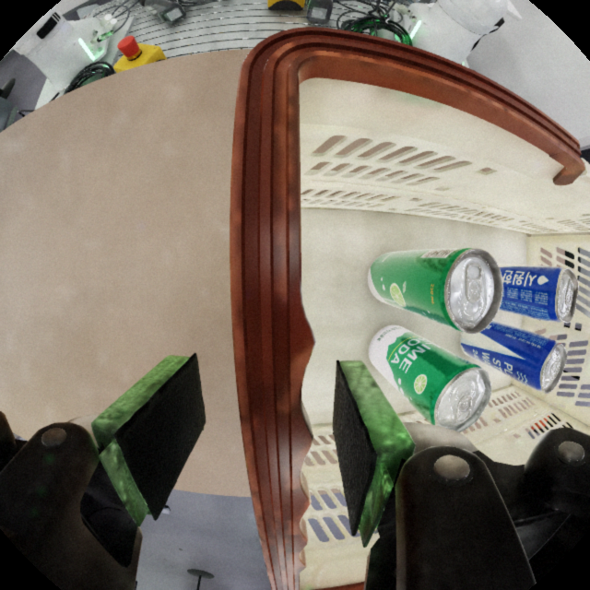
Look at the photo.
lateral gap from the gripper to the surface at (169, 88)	left 145 mm
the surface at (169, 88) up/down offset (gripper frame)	up 258 mm
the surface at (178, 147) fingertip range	276 mm
